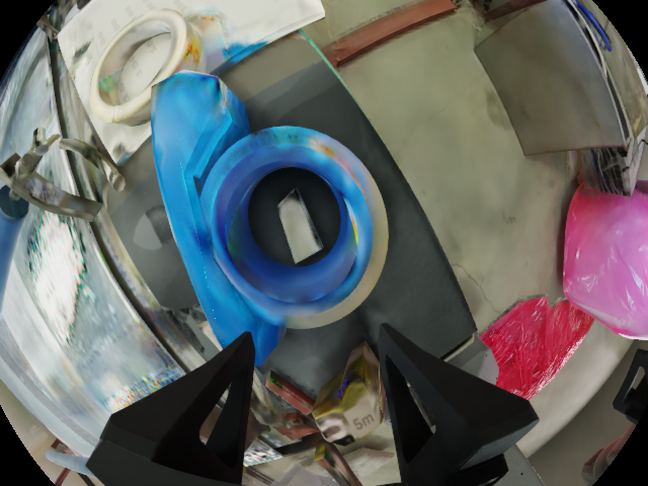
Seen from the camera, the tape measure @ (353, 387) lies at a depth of 157 mm.
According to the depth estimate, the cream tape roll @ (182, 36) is 109 mm from the camera.
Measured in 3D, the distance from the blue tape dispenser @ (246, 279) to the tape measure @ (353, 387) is 109 mm.
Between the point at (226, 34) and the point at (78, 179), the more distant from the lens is the point at (78, 179).
